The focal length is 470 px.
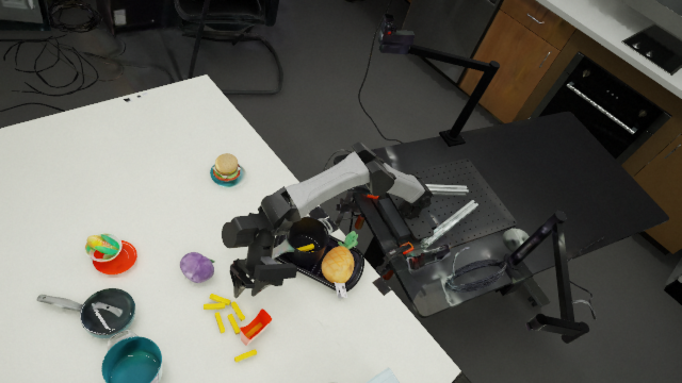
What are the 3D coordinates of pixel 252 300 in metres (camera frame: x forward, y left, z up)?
(1.192, 0.225, -0.276)

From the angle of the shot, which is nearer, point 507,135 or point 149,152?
point 149,152

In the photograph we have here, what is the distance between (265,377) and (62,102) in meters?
2.078

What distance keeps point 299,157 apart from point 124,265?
60.59 inches

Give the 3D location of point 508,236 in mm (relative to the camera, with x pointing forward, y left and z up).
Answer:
(1452, -517, -140)

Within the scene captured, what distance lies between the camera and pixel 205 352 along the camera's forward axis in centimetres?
108.5

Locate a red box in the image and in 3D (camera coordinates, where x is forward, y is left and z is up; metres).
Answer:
(264,314), at (1.119, 0.181, -0.292)

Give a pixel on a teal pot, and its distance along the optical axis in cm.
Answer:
(131, 351), 103.5 cm

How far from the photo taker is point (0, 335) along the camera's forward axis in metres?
1.004

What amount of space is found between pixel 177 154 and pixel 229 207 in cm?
24.9

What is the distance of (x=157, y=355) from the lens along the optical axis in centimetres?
103.4

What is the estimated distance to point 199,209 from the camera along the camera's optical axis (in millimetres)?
1326

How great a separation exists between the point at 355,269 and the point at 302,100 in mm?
1839

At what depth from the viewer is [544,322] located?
1.007 meters

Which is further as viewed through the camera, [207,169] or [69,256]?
[207,169]

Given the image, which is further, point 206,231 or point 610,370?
point 610,370

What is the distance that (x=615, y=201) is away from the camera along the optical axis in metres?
1.789

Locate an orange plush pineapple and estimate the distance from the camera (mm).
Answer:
[335,260], 1230 mm

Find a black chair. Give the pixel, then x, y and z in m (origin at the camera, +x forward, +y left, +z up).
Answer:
(239, 20), at (2.461, 0.531, 0.893)

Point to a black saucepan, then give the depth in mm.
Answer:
(306,229), 1325 mm

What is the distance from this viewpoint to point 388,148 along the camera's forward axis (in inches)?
65.50

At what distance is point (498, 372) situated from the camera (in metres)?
2.099
